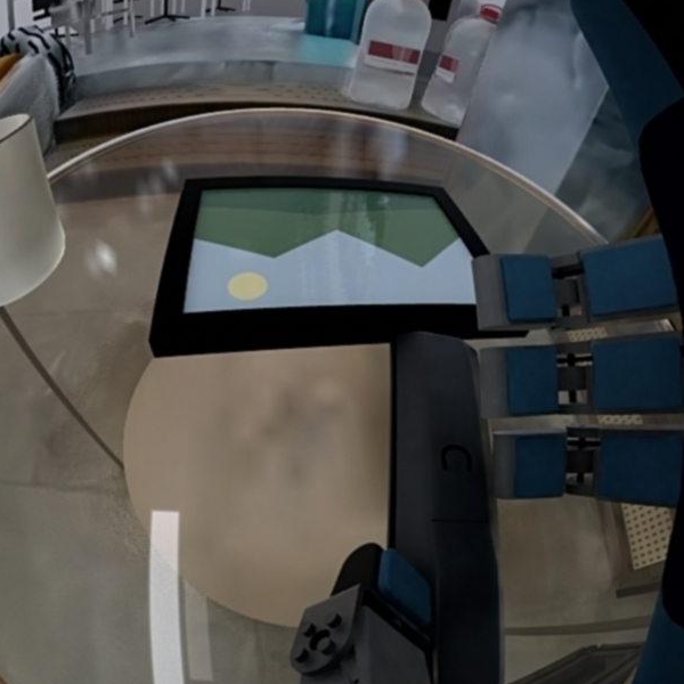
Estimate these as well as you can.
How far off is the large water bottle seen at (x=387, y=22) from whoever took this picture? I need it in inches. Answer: 40.8 inches
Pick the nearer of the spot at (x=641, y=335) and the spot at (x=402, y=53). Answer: The spot at (x=641, y=335)
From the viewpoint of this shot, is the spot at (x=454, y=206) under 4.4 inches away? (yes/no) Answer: No
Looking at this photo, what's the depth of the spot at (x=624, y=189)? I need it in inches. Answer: 23.6 inches
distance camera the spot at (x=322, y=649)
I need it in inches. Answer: 2.4 inches
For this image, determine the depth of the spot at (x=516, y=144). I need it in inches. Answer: 28.3 inches
